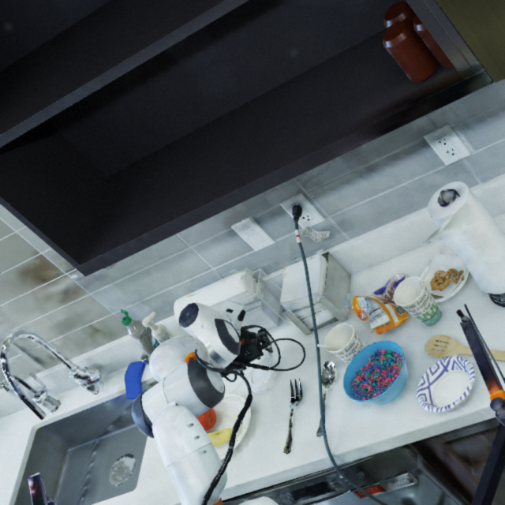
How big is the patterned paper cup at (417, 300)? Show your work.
Actual span ≈ 13.3 cm
Edges: (400, 282), (438, 321)
Apparent span = √((438 − 400)² + (321 − 282)²) = 54 px
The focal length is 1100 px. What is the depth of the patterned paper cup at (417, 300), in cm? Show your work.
Depth = focal length × actual span ÷ apparent span = 1100 × 13.3 ÷ 54 = 270.9 cm
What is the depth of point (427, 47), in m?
2.223
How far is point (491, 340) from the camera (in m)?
2.596
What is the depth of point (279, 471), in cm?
277.2
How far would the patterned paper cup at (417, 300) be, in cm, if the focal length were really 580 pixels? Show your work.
Depth = focal length × actual span ÷ apparent span = 580 × 13.3 ÷ 54 = 142.9 cm
